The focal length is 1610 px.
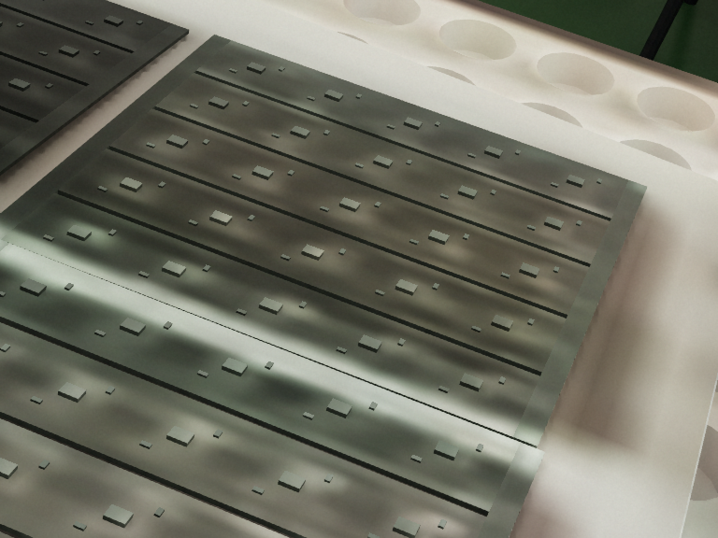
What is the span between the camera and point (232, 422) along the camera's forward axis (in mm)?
286

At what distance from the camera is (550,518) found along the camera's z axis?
0.28 metres

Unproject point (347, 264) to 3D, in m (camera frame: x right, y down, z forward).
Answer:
(-0.002, -0.001, 0.337)

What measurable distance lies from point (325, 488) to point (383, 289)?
0.217ft

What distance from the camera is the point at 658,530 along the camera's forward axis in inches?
11.35

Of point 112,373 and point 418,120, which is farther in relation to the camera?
point 418,120

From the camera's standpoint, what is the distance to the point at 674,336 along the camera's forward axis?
344mm

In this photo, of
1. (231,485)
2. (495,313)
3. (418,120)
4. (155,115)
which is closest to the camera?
(231,485)

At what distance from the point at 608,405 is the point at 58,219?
117mm

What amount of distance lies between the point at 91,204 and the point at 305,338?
59 mm

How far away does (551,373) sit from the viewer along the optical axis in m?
0.32

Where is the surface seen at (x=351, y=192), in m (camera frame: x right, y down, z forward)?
(-0.002, -0.017, 0.363)

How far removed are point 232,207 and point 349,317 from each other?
0.04 metres

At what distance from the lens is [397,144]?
1.273ft

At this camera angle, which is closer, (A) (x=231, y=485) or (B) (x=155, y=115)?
(A) (x=231, y=485)

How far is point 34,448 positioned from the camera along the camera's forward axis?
0.27 meters

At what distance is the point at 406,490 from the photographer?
11.03 inches
